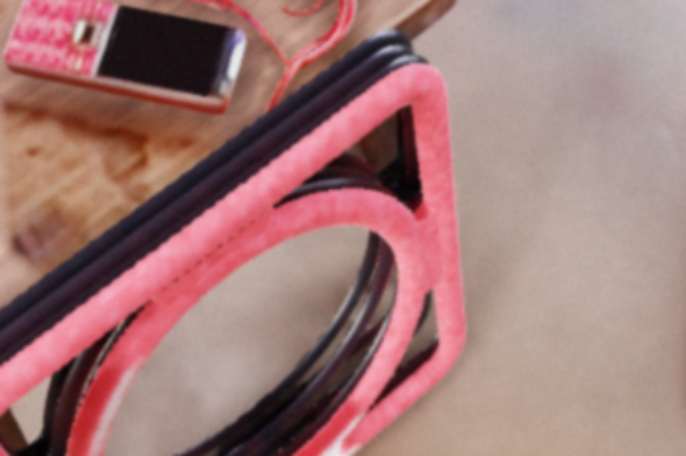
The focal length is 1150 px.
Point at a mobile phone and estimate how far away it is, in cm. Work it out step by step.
Location: (85, 34)
Edge pixels: (13, 28), (237, 74)
Size in pixels = √((237 - 13)² + (74 - 28)²) = 229 px
Physical size ≈ 12.1 cm
Distance from the camera = focal length × physical size / size in pixels = 1150 × 12.1 / 229 = 60.8 cm
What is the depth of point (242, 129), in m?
0.61
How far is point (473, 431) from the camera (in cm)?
87.3
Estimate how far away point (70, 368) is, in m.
0.62
